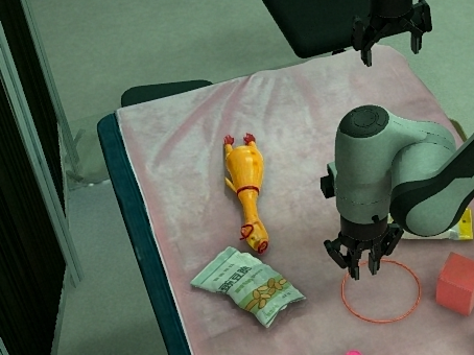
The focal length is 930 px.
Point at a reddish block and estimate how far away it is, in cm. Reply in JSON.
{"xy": [460, 296], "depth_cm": 160.5}
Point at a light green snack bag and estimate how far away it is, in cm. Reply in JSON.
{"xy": [274, 296], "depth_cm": 164.2}
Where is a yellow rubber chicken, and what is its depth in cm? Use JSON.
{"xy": [246, 172], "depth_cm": 182.8}
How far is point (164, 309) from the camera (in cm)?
166.1
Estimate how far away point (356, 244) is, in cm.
147.4
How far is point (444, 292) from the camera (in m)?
1.624
